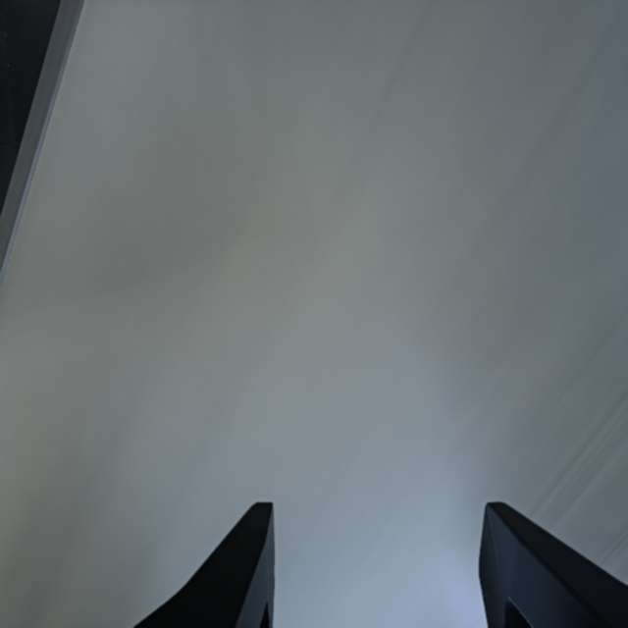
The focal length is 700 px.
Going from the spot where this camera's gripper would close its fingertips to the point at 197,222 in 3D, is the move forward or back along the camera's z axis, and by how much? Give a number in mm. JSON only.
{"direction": "forward", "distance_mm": 45}

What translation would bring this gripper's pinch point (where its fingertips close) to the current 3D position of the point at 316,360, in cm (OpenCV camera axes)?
(-0.9, -2.2, 8.2)

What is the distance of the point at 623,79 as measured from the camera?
17.7 cm

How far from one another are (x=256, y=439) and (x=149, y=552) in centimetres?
5.1

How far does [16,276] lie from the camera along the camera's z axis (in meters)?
0.148

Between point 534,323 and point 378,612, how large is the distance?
0.474 ft

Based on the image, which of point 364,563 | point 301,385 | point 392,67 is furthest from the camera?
point 364,563

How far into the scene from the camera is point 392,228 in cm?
17.7

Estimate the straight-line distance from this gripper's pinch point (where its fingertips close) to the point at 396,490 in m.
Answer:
0.135

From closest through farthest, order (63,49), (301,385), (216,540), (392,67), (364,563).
1. (63,49)
2. (392,67)
3. (301,385)
4. (216,540)
5. (364,563)

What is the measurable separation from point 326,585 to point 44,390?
0.143 m

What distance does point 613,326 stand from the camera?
0.769 ft

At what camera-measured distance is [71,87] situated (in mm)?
131

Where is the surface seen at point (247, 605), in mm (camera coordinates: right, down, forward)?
(-7, 32, 75)

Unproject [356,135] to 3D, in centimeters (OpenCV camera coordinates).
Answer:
(1.0, -4.0, 15.8)

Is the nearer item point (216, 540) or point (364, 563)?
point (216, 540)

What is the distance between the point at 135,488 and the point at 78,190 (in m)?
0.092

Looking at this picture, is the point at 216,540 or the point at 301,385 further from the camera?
the point at 216,540

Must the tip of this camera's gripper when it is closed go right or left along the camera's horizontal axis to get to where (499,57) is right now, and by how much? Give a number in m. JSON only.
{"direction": "right", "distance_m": 0.033}

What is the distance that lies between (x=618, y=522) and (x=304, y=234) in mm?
238

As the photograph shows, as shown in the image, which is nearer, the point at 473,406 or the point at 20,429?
the point at 20,429

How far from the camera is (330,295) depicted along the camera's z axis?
18.2 cm

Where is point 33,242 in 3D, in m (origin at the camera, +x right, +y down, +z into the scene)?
(-0.058, -0.015, 0.145)

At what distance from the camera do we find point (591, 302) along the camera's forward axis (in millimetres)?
223

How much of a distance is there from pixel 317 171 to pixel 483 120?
4.3 centimetres

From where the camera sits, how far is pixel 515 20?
0.513 feet

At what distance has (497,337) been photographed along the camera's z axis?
0.708 ft
